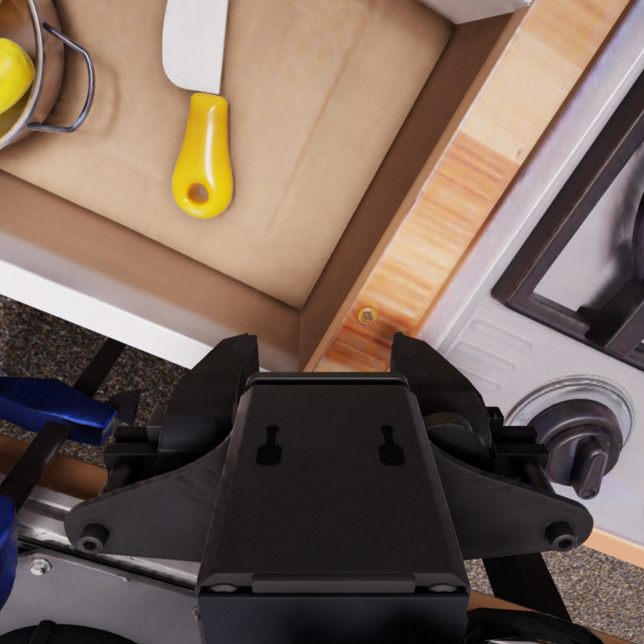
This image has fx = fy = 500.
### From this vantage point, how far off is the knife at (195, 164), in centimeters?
about 21.9 centimeters

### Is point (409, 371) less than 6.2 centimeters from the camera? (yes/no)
no

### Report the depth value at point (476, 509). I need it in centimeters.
about 9.4 centimeters

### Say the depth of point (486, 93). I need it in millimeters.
about 146 millimeters

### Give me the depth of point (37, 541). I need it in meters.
about 0.207 meters

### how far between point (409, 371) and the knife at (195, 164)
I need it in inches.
about 5.8 inches

